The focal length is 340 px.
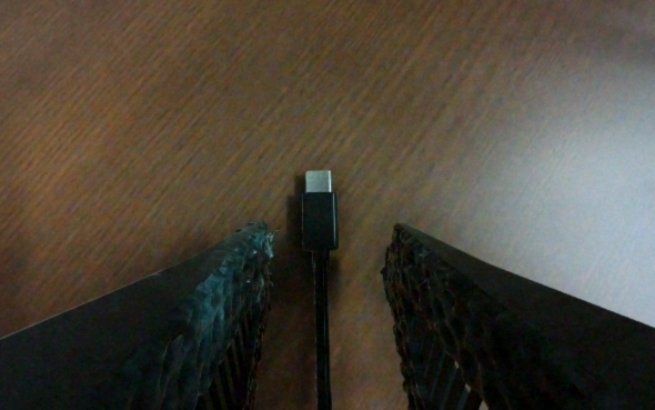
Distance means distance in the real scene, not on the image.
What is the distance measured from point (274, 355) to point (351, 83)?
0.302 ft

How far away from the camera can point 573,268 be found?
10.8 cm

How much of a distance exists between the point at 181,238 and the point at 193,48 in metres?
0.069

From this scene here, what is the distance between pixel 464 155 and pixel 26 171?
5.70 inches

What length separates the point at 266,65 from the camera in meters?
0.123

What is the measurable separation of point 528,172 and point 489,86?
0.110 feet

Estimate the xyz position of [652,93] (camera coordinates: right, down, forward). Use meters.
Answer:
(0.113, -0.039, 0.123)

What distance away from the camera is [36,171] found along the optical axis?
111 millimetres

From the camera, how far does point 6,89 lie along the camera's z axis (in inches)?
4.65

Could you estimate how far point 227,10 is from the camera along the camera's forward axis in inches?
5.04

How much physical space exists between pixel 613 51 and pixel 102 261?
18.9 centimetres

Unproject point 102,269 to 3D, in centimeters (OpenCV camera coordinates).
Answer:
(-6.9, 2.0, 10.4)

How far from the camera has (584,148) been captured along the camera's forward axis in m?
0.118

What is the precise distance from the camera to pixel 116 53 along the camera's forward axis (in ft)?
0.402

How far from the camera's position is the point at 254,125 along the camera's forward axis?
4.60 inches

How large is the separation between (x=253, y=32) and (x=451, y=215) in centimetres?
9.5

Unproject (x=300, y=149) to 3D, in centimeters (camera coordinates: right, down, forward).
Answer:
(-0.9, -1.9, 11.5)

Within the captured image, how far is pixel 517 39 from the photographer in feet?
0.419
